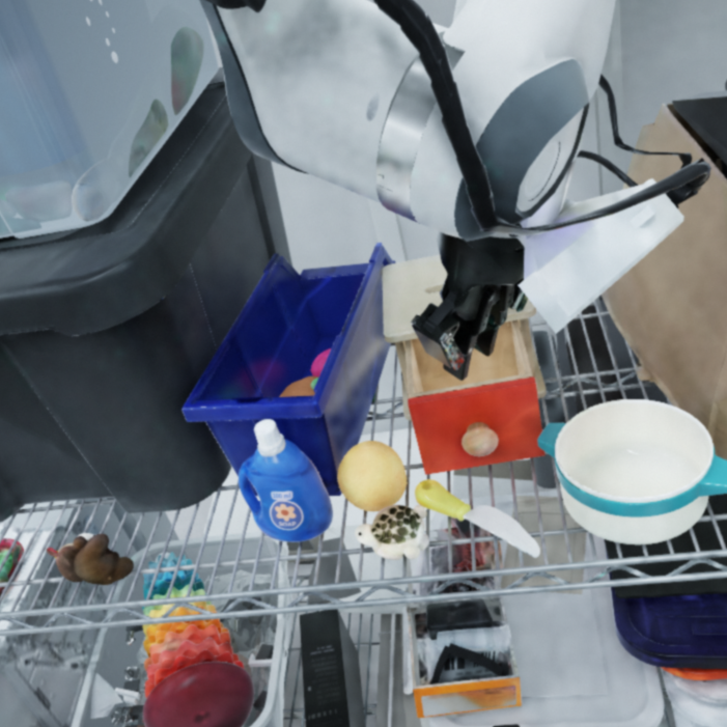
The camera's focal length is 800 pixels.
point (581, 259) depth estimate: 50.2 cm
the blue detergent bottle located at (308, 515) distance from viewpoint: 72.0 cm
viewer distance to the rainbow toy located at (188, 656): 111.6 cm
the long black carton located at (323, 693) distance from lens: 114.7 cm
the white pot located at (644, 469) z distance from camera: 72.6 cm
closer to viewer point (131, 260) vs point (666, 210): point (666, 210)
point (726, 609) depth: 99.8 cm
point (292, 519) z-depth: 71.9 cm
